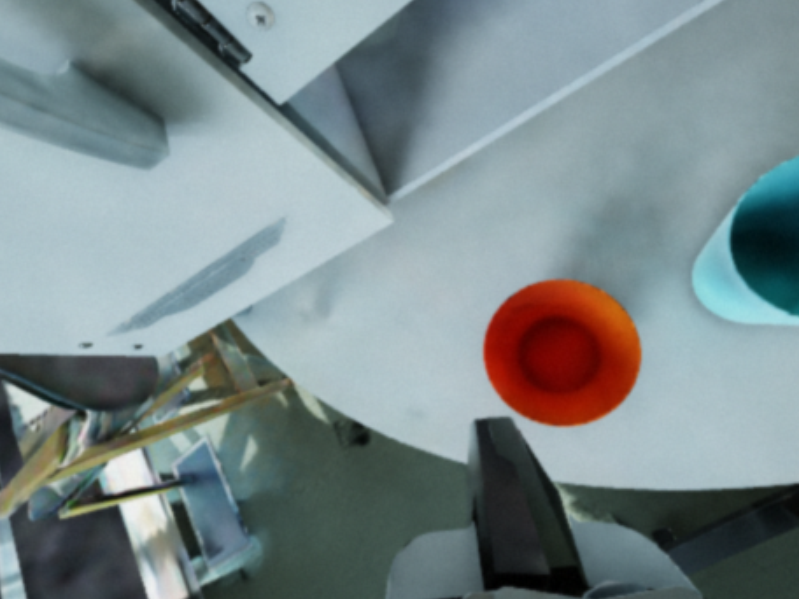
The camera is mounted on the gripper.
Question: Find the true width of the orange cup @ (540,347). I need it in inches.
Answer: ~3.1 inches

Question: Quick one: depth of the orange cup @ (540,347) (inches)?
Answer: ~10.4 inches

